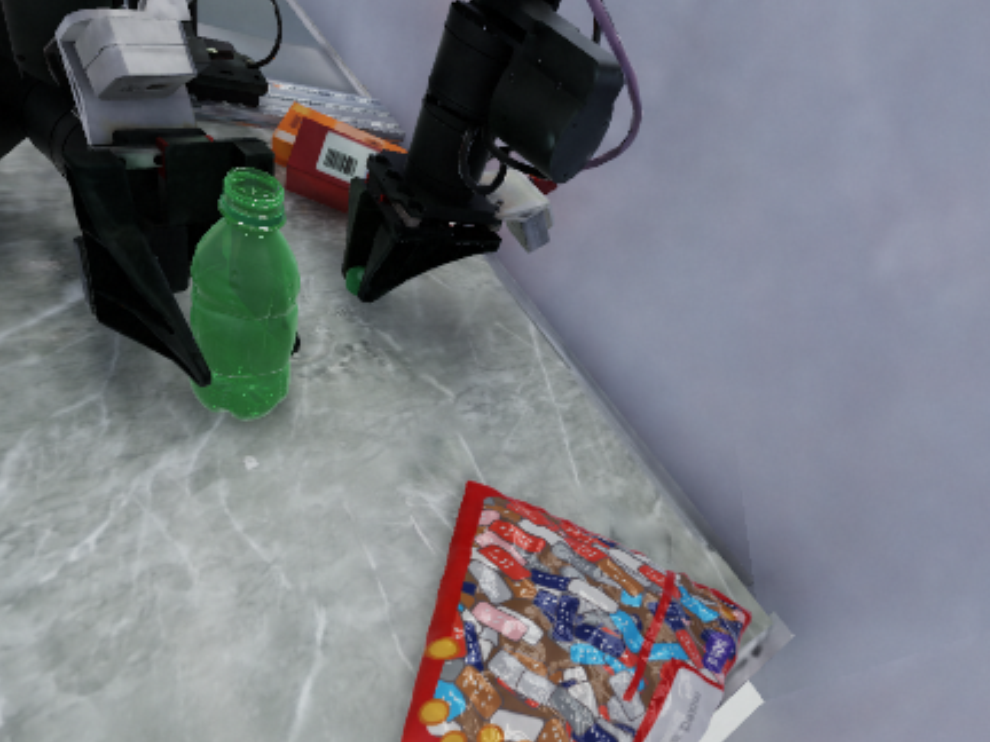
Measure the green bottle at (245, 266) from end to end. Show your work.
Physical size ≈ 15.0 cm
Endpoints: (245, 167), (245, 420)
Size in the image = 420 - 167 = 253 px
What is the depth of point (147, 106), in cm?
28.1
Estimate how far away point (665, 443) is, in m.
0.51
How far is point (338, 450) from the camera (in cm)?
38.2
